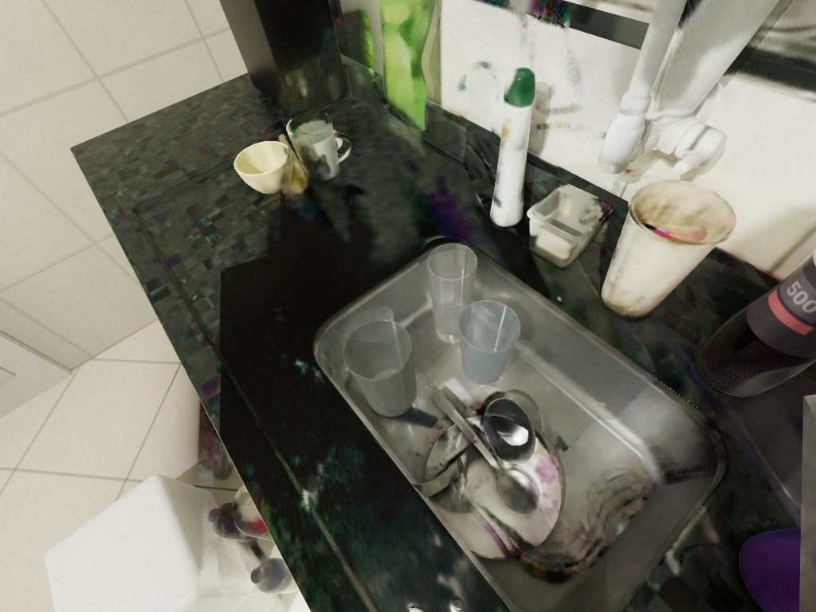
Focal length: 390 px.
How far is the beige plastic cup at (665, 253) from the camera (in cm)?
43.1
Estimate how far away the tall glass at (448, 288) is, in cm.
59.4
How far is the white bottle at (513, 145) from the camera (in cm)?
54.0
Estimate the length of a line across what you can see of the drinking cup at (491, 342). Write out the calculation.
Physical span ≈ 7.7 cm
Edge pixels: (459, 342), (516, 342)
Span in pixels = 516 - 459 = 57 px
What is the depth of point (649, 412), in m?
0.50
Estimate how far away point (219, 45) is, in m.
1.33
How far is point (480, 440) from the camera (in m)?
0.57
